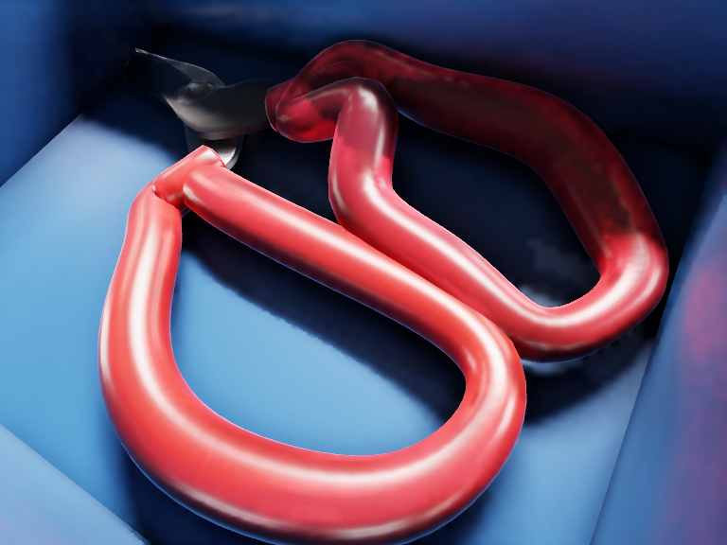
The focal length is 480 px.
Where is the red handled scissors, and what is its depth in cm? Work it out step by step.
Pixel: (609, 197)
Endpoints: (113, 274), (643, 320)
Size in the image = sqrt((643 - 113)**2 + (320 - 274)**2) = 532 px
Actual size ~ 10.3 cm
Distance from the camera = focal length * actual size / size in the image = 480 * 10.3 / 532 = 9.3 cm
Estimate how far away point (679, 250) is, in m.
0.101
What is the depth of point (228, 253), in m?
0.122
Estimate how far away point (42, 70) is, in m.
0.151
